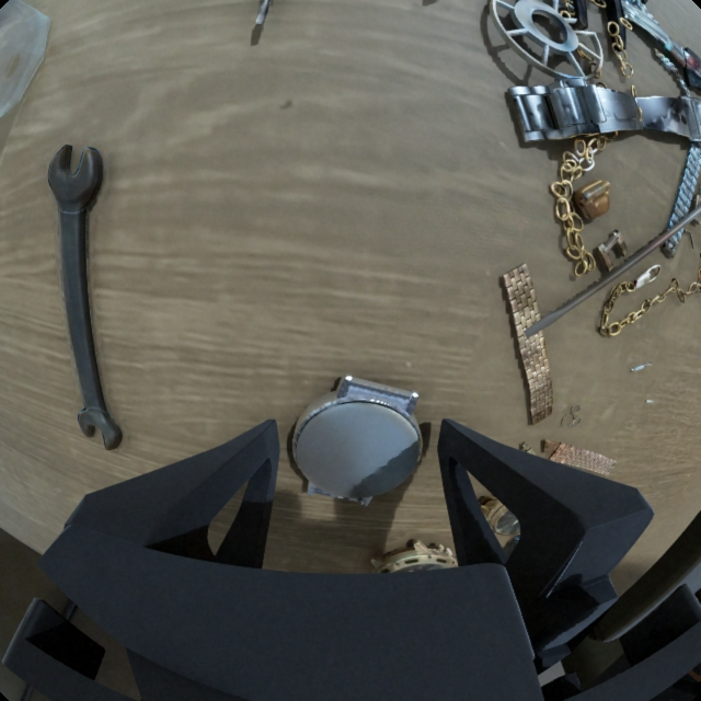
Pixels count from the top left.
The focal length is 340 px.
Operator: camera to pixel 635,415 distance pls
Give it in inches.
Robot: 5.1
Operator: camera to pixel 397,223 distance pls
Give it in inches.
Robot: 3.8
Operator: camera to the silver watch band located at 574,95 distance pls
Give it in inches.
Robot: 2.6
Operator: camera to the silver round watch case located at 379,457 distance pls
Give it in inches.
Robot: 4.6
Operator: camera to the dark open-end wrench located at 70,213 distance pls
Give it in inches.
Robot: 3.4
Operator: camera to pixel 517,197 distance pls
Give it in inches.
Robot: 3.7
